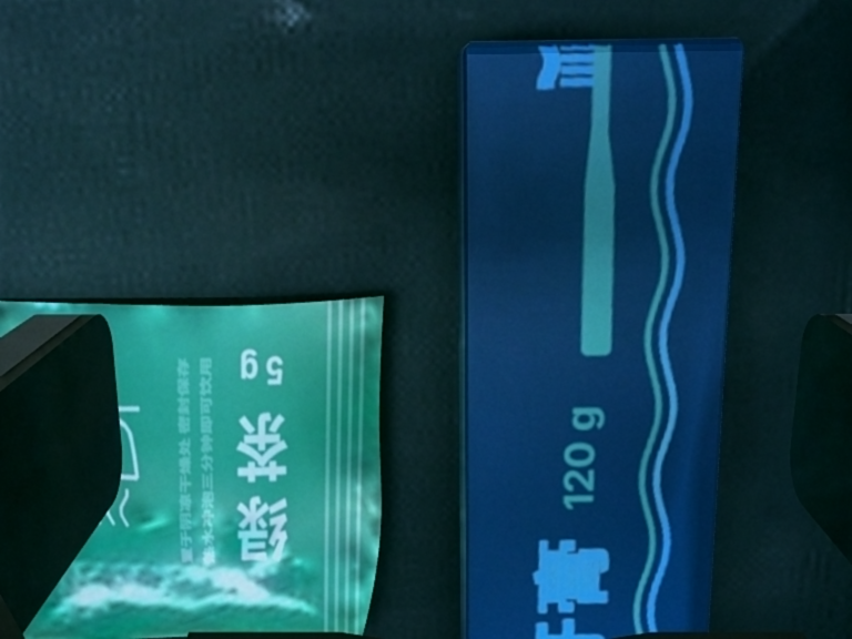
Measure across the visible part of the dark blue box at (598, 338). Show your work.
True size ≈ 5.3 cm
Endpoints: (458, 338), (726, 338)
Apparent size = 726 − 458 = 268 px
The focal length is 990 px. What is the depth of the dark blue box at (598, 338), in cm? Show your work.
Distance = focal length × true size ÷ apparent size = 990 × 5.3 ÷ 268 = 19.6 cm
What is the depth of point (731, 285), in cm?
23.6
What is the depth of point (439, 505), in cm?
25.0
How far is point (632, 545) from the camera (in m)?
0.207
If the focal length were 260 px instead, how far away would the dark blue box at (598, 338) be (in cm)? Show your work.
Distance = focal length × true size ÷ apparent size = 260 × 5.3 ÷ 268 = 5.1 cm
